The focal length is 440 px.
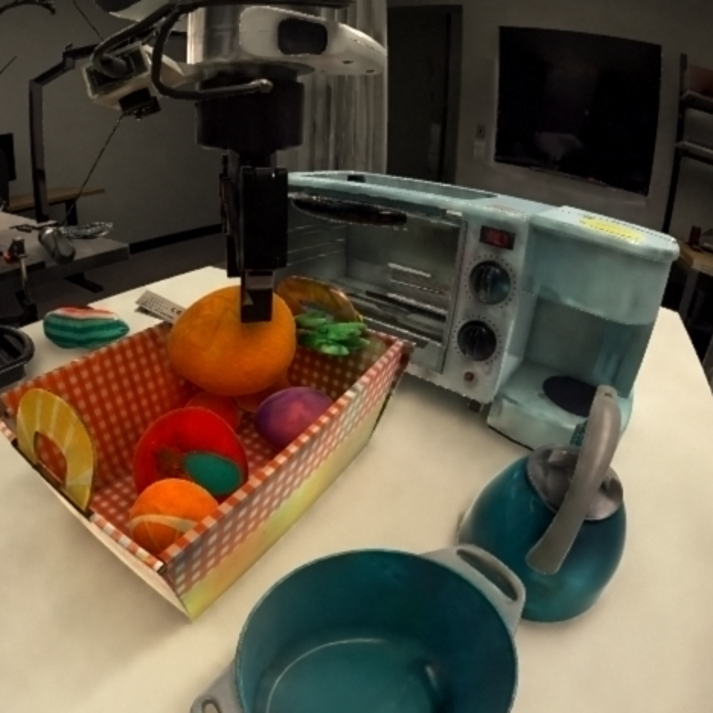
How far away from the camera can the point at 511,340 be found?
38.9 cm

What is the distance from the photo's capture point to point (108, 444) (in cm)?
29.1

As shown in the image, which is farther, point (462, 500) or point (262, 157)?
point (462, 500)

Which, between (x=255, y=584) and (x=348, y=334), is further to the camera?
(x=348, y=334)

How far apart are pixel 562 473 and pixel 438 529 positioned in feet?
0.34

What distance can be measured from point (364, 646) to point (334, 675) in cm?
2.6

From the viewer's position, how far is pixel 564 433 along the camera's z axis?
1.215 ft

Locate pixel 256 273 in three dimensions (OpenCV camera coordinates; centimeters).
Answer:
(-6.0, -5.0, 25.9)

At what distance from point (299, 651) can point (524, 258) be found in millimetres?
323

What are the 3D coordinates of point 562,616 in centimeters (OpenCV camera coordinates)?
(13.9, 16.3, 23.0)

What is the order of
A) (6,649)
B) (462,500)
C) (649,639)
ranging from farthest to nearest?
(462,500)
(649,639)
(6,649)

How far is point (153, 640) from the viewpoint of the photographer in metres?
0.20

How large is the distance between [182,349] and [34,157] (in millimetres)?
871

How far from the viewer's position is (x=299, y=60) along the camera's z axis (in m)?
0.21

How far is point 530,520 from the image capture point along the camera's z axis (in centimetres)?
23.7

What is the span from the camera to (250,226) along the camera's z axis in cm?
23.2

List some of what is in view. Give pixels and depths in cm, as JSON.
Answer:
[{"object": "teal pot", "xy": [322, 660], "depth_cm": 20.6}, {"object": "large orange toy fruit", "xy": [204, 335], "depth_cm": 29.5}, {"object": "teal kettle", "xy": [550, 567], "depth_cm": 21.5}]

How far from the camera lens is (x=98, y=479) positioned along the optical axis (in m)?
0.28
